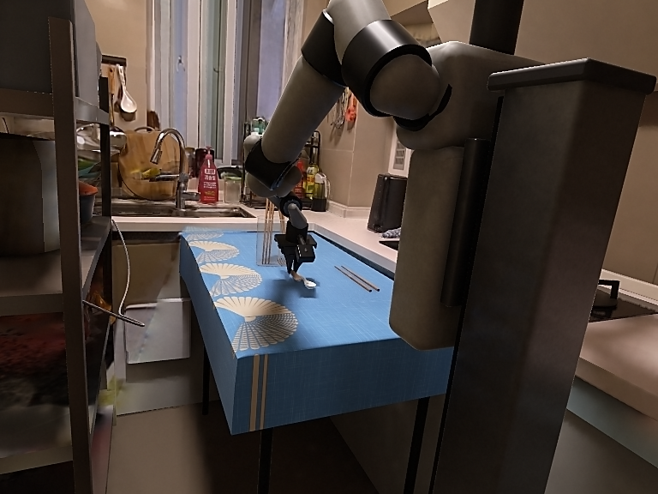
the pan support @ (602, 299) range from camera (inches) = 40
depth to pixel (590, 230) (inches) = 17
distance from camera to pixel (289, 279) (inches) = 46
